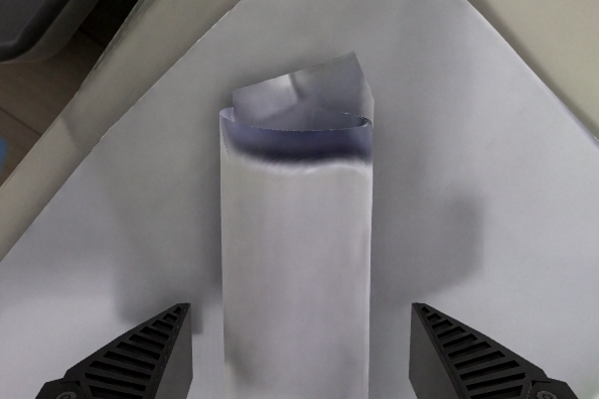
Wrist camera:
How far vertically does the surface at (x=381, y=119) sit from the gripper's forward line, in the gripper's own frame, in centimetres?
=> up 7.0
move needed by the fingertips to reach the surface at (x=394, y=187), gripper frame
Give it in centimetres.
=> right 3.6, up 4.4, forward 2.5
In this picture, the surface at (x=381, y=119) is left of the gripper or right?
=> right
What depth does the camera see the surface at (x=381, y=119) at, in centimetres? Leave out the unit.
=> 19.8
